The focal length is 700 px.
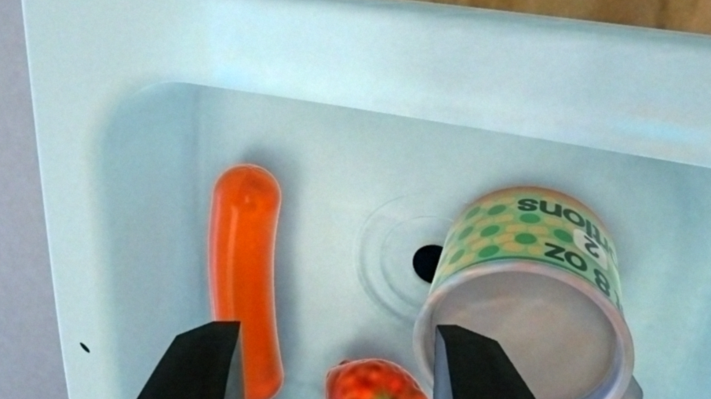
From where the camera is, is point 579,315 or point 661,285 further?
point 661,285

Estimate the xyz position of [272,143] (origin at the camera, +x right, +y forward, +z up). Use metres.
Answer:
(-0.032, 0.269, 0.022)

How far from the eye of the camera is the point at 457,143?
250mm

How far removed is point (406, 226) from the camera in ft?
0.892

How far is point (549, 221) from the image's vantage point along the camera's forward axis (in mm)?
223

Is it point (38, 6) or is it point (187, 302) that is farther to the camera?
point (187, 302)

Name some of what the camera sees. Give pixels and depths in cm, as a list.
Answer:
- orange red toy sausage [253,208]: 25.4 cm

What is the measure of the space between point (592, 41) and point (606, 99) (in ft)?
0.048

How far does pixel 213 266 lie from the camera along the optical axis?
10.61 inches

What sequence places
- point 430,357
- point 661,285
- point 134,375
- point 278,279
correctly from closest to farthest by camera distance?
point 430,357 < point 661,285 < point 134,375 < point 278,279

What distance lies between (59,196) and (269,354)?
0.353 feet

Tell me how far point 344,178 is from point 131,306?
0.308ft

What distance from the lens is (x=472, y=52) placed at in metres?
0.177

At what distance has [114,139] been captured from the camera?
0.228 metres

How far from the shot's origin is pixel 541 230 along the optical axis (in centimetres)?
21.7

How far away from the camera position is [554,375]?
220 millimetres

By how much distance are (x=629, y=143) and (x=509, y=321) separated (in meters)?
0.068

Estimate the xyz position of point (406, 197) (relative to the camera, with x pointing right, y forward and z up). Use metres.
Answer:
(0.020, 0.265, 0.001)
